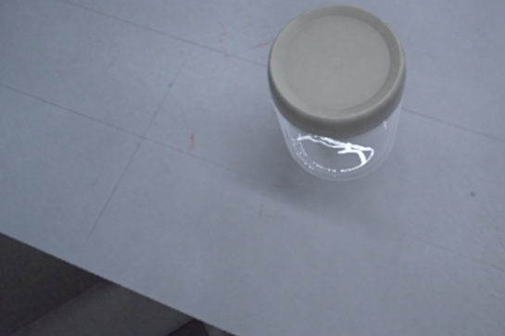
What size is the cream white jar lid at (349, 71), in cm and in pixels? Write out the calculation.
Physical size ≈ 7.9 cm
Endpoints: (268, 71), (405, 71)
Size in the image = 405 - 268 = 137 px
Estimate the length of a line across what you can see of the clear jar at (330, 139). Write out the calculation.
Physical size ≈ 7.3 cm
Endpoints: (286, 142), (395, 135)
Size in the image = √((395 - 286)² + (142 - 135)²) = 109 px
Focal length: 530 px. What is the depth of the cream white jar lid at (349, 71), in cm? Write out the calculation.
Depth = focal length · physical size / size in the image = 530 · 7.9 / 137 = 30.6 cm
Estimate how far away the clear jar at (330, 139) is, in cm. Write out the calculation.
Depth = focal length · physical size / size in the image = 530 · 7.3 / 109 = 35.5 cm
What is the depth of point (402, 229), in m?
0.373
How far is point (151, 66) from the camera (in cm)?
45.0
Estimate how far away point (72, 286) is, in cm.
104.0
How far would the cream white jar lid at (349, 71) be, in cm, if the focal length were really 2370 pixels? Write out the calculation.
Depth = focal length · physical size / size in the image = 2370 · 7.9 / 137 = 136.7 cm
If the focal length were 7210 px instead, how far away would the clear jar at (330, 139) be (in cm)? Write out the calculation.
Depth = focal length · physical size / size in the image = 7210 · 7.3 / 109 = 482.9 cm
